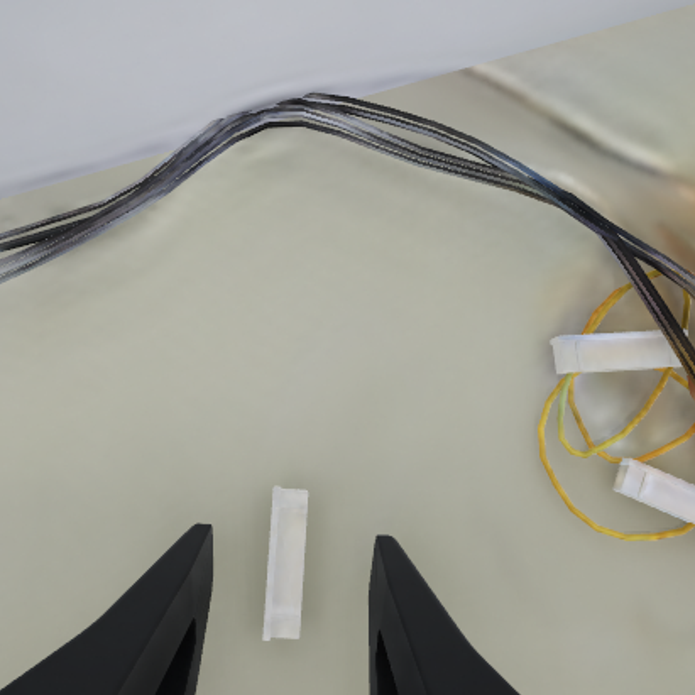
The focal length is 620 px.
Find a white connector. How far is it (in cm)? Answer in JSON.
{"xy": [279, 584], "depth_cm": 13.0}
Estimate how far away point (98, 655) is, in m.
0.07
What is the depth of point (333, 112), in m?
0.15
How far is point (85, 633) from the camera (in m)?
0.07
